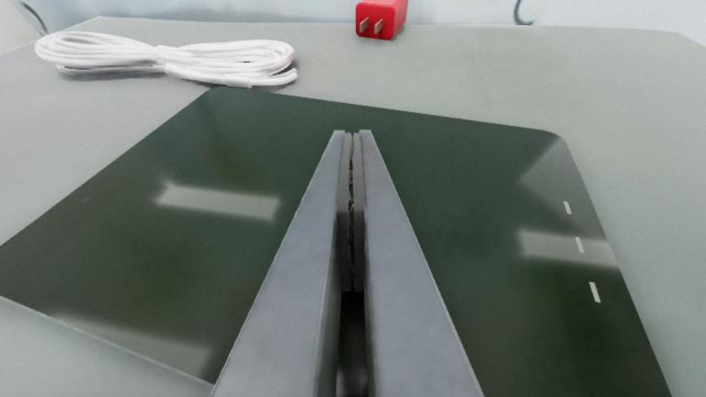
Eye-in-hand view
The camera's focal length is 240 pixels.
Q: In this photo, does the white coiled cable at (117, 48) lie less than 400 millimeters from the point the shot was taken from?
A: yes
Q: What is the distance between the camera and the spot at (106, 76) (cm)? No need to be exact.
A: The spot at (106, 76) sits about 18 centimeters away.
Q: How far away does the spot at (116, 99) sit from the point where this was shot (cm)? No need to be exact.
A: Estimated at 16 centimeters.
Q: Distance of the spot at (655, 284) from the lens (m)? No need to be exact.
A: Estimated at 0.08 meters.
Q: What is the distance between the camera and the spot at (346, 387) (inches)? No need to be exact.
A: 2 inches from the camera.
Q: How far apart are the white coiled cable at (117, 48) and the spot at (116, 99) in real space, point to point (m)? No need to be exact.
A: Around 0.05 meters.
